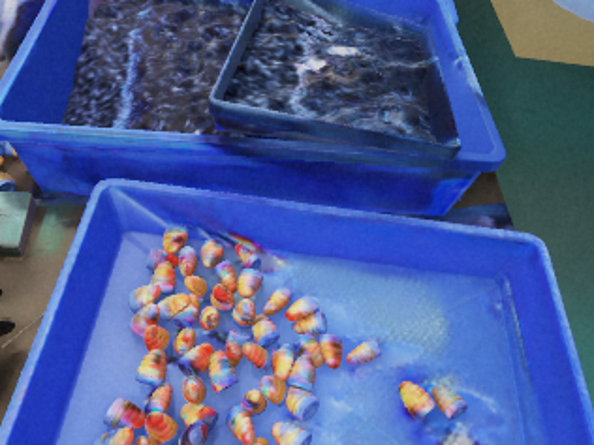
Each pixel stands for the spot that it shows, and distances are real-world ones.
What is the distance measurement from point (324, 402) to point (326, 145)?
26.8cm

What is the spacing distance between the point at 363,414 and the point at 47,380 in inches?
11.52

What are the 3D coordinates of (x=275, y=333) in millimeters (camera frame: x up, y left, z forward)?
(-114, 22, 479)

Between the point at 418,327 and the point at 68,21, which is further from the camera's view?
the point at 68,21

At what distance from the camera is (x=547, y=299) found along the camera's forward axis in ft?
1.615

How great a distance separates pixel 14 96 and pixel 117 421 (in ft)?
1.164

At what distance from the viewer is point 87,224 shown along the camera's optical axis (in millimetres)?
475

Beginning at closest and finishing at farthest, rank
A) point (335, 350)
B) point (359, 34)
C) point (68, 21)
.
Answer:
1. point (335, 350)
2. point (68, 21)
3. point (359, 34)

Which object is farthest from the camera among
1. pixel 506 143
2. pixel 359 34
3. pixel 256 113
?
pixel 506 143

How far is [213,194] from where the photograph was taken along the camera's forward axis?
51.8 centimetres

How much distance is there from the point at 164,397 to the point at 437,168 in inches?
14.74

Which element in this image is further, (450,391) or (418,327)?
(418,327)

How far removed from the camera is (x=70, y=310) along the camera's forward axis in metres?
0.439

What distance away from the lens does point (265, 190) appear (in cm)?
58.3

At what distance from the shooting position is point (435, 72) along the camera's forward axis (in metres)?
0.631

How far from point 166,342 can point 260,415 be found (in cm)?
11.6

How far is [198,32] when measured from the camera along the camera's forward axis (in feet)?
2.365

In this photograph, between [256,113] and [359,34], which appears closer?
[256,113]

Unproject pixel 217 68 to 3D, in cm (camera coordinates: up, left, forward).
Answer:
(21.2, 11.1, 68.1)

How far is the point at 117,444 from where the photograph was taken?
1.296 feet

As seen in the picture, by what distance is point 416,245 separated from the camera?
0.551 metres

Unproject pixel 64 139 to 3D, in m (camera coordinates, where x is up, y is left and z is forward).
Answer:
(0.082, 0.233, 0.486)

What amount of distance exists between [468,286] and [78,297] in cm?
43.8
